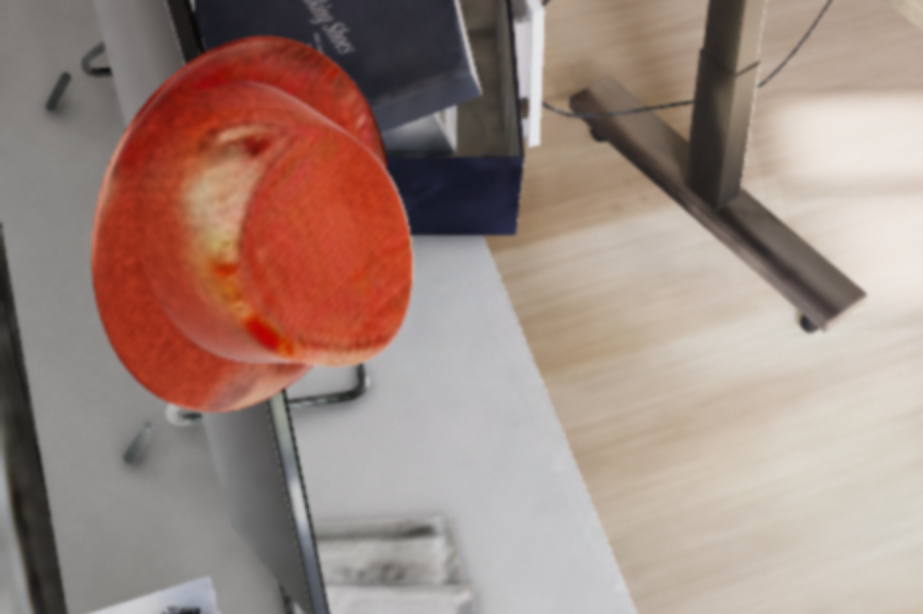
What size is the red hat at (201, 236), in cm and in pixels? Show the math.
Physical size: about 17.8 cm
Edges: (91, 273), (388, 174)
Size in pixels = sqrt((388 - 91)^2 + (273 - 174)^2) = 313 px
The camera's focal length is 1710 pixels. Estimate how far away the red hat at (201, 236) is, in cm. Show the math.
Depth = focal length * physical size / size in pixels = 1710 * 17.8 / 313 = 97.2 cm
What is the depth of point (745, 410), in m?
2.346
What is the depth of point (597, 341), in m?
2.410
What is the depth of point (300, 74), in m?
1.050
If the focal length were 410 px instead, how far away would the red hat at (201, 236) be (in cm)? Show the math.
Depth = focal length * physical size / size in pixels = 410 * 17.8 / 313 = 23.3 cm
